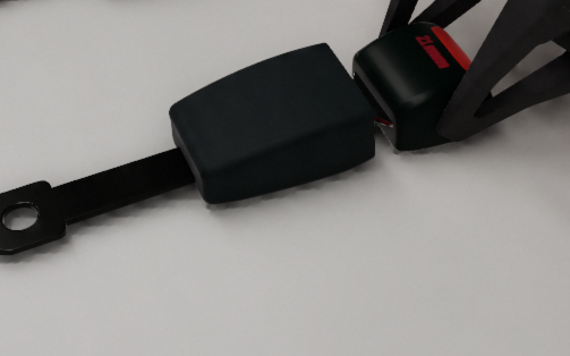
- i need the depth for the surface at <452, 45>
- 498 millimetres
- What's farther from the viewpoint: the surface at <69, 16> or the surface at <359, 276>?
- the surface at <69, 16>
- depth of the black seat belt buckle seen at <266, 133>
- 461 millimetres
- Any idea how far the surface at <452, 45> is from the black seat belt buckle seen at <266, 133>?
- 94 millimetres
